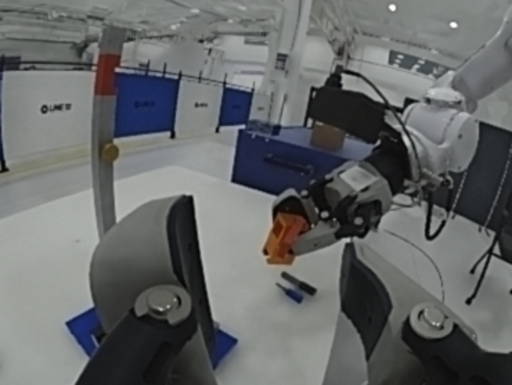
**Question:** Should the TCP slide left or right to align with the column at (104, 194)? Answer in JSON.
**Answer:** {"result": "left"}

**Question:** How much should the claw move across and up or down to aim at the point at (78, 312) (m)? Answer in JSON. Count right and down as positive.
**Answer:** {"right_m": -0.229, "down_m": 0.161}

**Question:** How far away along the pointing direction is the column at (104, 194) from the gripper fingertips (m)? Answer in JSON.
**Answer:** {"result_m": 0.081}

